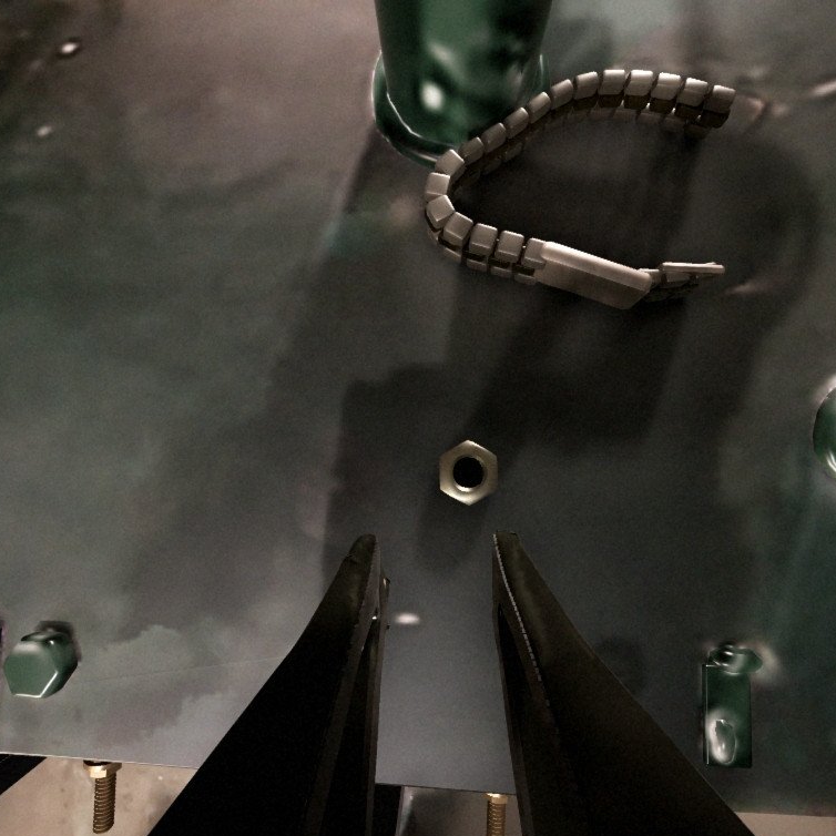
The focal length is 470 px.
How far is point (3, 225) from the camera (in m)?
0.144
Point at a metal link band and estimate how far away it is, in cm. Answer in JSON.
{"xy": [537, 267], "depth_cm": 12.2}
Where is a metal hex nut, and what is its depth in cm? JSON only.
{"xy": [451, 459], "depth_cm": 12.3}
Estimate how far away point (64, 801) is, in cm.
96.3
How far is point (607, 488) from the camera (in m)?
0.128
